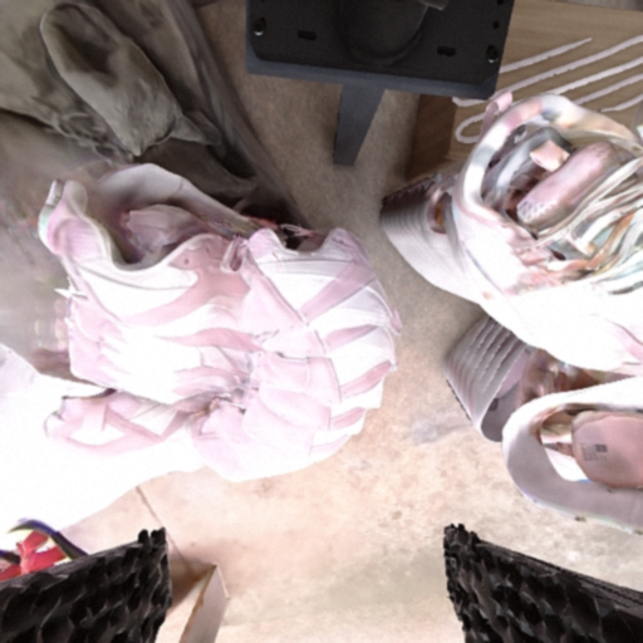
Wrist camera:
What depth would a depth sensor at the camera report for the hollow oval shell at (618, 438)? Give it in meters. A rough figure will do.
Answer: ~0.33 metres
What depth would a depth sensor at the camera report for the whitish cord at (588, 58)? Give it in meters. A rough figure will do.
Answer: ~0.37 metres
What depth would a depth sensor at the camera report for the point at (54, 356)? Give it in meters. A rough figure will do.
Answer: ~0.42 metres
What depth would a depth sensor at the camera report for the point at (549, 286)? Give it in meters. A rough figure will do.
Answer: ~0.22 metres
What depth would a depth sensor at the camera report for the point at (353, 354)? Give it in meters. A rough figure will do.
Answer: ~0.23 metres
